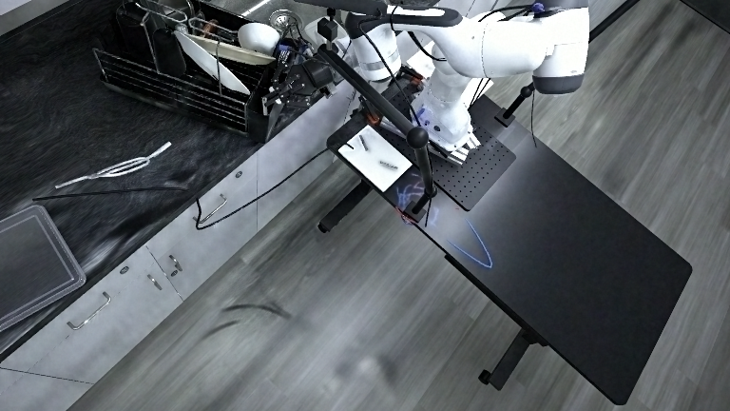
Question: In this picture, how far from the camera is the base cabinet door near (136, 299)?
Answer: 143 centimeters.

Question: The white plate near (201, 53) and the white bowl near (264, 41): which of them is farther from the lens?
Answer: The white bowl.

Question: Give the range difference of point (363, 280) relative to point (163, 97).
Answer: 83 centimeters.

